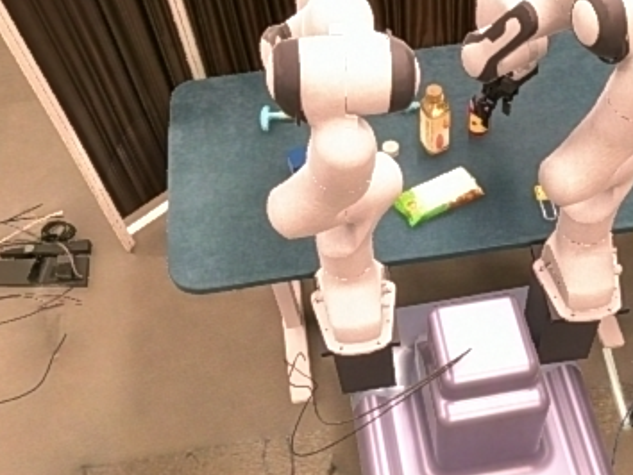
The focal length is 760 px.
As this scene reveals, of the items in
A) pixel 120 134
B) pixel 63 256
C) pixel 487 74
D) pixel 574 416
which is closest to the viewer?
pixel 487 74

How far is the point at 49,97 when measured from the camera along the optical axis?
2317mm

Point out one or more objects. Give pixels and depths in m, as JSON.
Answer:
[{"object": "drink bottle", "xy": [438, 104], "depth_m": 1.822}]

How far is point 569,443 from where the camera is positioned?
1.77 meters

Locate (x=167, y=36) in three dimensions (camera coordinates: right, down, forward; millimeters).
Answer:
(-437, -594, 2475)

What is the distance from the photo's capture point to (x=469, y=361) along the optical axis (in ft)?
5.02

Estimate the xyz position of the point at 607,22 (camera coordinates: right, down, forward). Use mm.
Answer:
(421, -308, 1103)

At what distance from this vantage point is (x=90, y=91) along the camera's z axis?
2409 millimetres

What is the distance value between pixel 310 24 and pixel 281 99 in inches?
5.44

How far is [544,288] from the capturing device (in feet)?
5.35

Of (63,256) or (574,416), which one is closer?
(574,416)

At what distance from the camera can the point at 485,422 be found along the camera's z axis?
1547 mm

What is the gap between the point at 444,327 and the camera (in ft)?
5.21

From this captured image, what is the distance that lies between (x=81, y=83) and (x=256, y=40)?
0.56 m

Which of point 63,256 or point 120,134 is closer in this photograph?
point 120,134

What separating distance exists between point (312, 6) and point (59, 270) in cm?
186.4

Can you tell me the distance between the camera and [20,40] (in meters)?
2.18

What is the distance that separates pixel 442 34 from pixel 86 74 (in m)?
1.19
